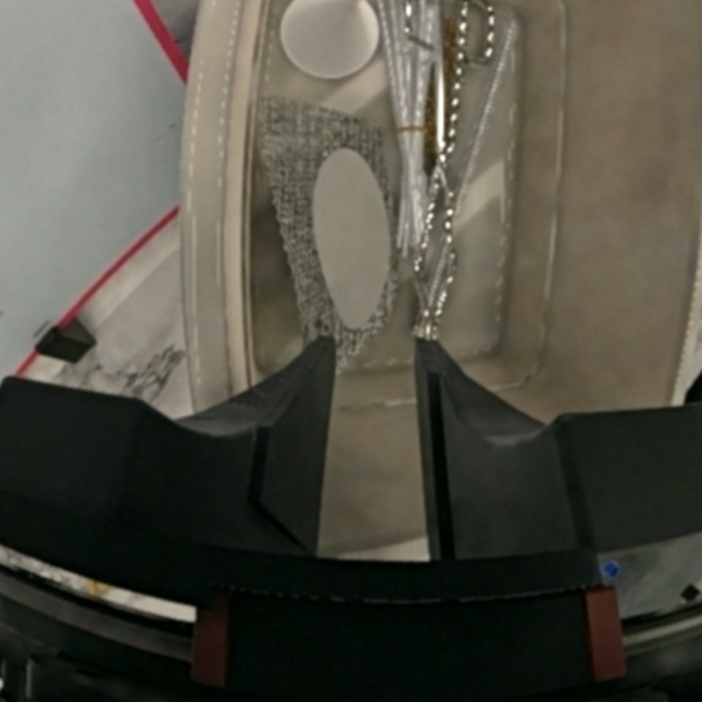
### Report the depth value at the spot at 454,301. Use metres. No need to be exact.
About 0.29 m

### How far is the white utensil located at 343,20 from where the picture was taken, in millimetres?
About 183 mm

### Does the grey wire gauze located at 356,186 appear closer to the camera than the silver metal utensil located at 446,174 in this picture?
Yes

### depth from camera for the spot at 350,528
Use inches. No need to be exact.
About 7 in

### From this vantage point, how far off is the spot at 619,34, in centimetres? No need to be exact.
About 17 cm

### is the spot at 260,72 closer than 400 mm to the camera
Yes

